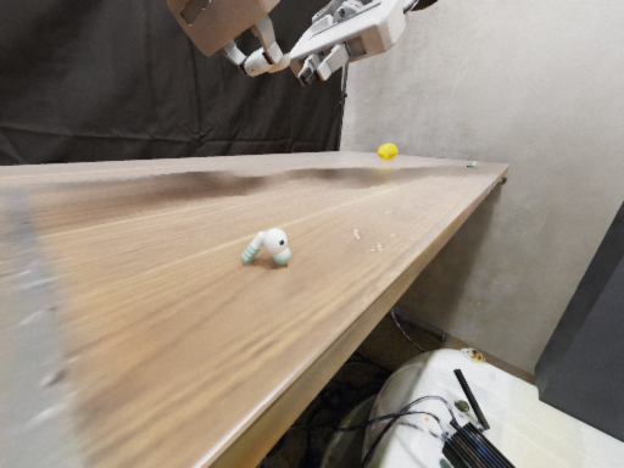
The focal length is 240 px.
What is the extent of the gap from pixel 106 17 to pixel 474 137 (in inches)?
48.63

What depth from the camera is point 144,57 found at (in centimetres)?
63.3

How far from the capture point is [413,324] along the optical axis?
1309mm

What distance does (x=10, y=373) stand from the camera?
0.269ft

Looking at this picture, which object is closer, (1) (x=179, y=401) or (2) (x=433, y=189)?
(1) (x=179, y=401)

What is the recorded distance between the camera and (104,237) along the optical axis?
18.6 cm

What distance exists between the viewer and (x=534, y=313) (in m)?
1.02

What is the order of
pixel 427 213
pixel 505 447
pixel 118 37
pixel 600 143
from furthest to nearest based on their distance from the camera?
pixel 600 143 > pixel 118 37 > pixel 505 447 > pixel 427 213

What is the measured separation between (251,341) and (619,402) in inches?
32.97

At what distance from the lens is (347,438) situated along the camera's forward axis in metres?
0.82

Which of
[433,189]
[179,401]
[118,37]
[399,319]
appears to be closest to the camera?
[179,401]

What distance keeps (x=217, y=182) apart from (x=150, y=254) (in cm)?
26.1

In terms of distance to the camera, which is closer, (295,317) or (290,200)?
(295,317)

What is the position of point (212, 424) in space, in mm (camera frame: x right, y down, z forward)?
(-29, 55, 70)

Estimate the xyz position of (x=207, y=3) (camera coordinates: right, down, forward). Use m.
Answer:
(-0.122, -0.270, 0.284)

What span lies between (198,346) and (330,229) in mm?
145

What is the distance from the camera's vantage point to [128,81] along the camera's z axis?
616 millimetres

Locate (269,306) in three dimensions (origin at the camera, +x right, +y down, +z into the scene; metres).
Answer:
(-0.021, 0.035, 0.118)

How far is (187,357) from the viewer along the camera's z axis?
9.0 centimetres

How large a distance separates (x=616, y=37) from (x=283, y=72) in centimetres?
103.7

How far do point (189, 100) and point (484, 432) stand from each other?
1146 mm

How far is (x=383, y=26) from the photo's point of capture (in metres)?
0.28

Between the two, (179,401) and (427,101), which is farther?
(427,101)
